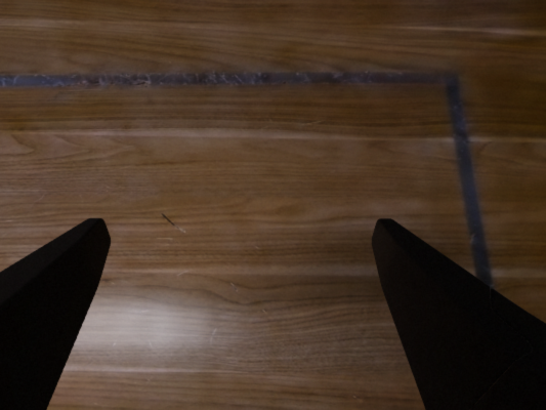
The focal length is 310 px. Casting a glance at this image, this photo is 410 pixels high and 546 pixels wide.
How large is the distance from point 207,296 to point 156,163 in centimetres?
17.9

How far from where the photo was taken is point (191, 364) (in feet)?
1.131

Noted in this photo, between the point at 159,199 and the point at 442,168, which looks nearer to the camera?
the point at 159,199

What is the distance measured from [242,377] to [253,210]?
18.9cm

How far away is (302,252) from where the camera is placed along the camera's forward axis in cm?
38.2

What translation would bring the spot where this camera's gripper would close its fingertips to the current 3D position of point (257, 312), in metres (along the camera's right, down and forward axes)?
(-0.008, 0.115, 0.261)

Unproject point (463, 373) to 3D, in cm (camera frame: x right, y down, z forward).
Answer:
(3.8, 3.4, 6.6)

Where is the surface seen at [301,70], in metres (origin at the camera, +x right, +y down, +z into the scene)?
(0.039, -0.188, 0.442)

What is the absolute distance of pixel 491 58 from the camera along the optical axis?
0.465 meters

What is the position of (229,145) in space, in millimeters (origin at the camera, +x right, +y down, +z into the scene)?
(-57, -78, 409)

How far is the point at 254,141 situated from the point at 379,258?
13.16 inches

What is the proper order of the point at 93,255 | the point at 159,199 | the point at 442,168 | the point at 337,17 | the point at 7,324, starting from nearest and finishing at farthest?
1. the point at 7,324
2. the point at 93,255
3. the point at 159,199
4. the point at 442,168
5. the point at 337,17

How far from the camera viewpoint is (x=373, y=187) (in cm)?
40.8

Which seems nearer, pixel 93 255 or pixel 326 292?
pixel 93 255

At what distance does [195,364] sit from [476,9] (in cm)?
62.3

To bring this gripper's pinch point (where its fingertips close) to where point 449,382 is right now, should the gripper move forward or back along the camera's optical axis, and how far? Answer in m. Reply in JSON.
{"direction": "back", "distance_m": 0.031}

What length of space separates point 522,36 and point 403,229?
56.3cm

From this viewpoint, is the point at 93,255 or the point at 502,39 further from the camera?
the point at 502,39

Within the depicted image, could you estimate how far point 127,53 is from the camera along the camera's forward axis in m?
0.431

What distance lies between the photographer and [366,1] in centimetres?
47.7

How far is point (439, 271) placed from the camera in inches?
2.96

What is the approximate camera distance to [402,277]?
0.279ft

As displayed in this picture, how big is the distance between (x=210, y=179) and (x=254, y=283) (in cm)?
13.9

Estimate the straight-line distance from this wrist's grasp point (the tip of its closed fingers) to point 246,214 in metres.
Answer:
0.288

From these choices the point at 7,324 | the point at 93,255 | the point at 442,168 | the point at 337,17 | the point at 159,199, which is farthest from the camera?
the point at 337,17

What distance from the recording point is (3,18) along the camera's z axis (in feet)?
1.418

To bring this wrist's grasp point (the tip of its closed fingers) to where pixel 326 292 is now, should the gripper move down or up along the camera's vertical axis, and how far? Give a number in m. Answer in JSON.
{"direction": "down", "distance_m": 0.094}
